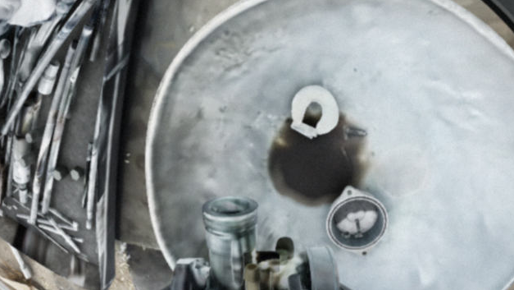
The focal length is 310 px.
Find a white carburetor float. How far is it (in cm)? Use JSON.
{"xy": [320, 92], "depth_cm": 23.6}
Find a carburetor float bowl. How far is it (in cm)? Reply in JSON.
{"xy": [365, 221], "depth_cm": 27.3}
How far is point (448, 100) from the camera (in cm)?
20.6
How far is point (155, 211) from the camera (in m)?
0.201
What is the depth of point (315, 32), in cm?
19.9
